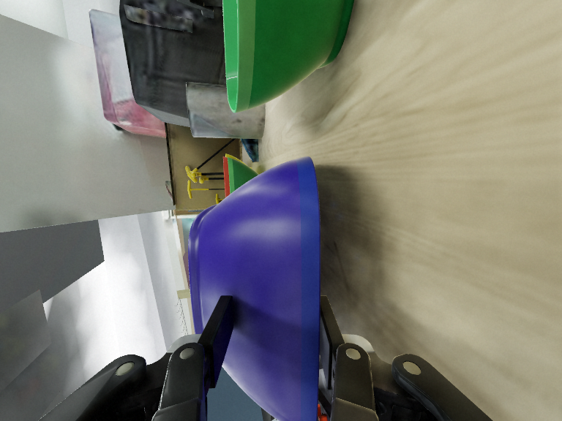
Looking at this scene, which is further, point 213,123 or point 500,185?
point 213,123

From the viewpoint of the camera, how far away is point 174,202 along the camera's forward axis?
935 millimetres

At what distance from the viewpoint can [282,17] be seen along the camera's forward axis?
0.365 feet

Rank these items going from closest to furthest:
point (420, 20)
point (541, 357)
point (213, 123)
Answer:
point (541, 357) < point (420, 20) < point (213, 123)

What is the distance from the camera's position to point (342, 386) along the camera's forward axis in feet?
0.21

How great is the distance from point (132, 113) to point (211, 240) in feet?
3.54

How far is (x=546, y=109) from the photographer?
62 millimetres

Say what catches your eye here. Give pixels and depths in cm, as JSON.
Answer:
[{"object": "purple bowl", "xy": [274, 243], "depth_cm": 10.5}]

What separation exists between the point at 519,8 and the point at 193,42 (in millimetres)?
666

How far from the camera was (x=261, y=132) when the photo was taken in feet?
1.52

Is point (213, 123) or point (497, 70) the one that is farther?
point (213, 123)

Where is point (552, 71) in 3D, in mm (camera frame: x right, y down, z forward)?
(80, -41, 61)

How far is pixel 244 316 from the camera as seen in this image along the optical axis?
118 mm

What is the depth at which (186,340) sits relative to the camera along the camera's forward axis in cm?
9.0

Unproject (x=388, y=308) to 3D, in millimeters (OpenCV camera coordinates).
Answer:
(68, 62, 130)

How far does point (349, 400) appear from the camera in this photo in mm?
60

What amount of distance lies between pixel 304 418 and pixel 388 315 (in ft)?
0.25

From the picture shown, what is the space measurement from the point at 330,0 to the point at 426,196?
0.13 meters
